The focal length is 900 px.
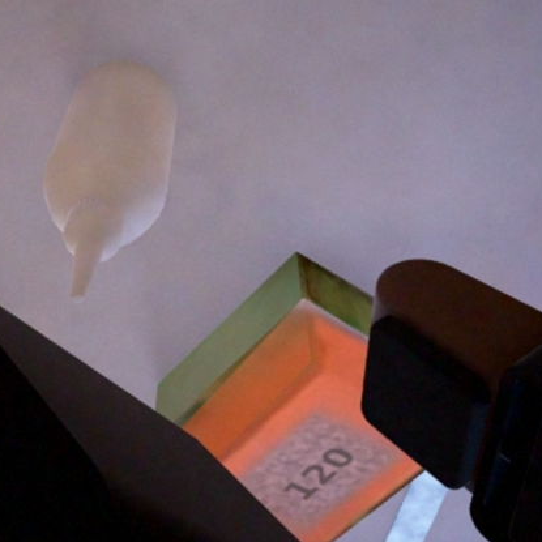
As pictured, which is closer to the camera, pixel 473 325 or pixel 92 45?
pixel 473 325

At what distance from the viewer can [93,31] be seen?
0.303 metres

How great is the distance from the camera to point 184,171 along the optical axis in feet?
1.099

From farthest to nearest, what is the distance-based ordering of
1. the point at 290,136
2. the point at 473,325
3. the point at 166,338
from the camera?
the point at 166,338 → the point at 290,136 → the point at 473,325

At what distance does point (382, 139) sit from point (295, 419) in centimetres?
10.6

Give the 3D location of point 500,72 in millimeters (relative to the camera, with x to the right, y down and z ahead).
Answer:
(81, -70, 318)

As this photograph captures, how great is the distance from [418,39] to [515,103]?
0.145 feet

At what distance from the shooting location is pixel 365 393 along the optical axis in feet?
0.487

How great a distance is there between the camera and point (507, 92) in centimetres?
32.2

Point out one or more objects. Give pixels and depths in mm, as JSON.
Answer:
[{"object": "squeeze bottle", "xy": [136, 141], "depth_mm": 260}]

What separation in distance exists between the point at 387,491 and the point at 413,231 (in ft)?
0.321

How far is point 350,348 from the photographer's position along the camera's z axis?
32.4cm

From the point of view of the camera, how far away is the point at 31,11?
29.9cm

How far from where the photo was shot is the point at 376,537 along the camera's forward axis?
45.1 cm

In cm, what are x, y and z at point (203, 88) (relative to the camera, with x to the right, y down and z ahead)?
(-2.4, -6.5, 31.7)

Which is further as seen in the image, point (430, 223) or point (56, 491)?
point (430, 223)

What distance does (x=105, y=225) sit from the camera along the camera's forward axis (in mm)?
241

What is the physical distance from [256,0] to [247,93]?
0.110 ft
